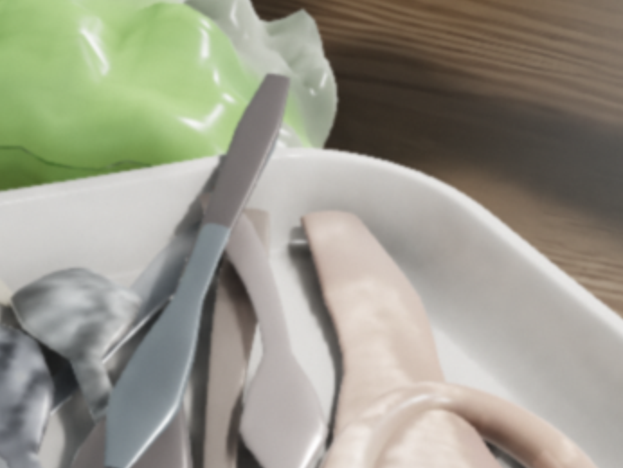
Can you see whether the white tray at 78,398 or the surface at 85,8 is farther from the camera?
Answer:
surface at 85,8
Where along the depth axis is the surface at 211,312, counting from the camera in cm?
Answer:
35.2
What's the camera's distance to the surface at 359,427 in cm?
Answer:
31.1
Find the depth of the surface at 171,134. [cm]
Answer:
41.9
Which is nearer in depth, the surface at 350,180 or the surface at 388,60?
Answer:
surface at 350,180
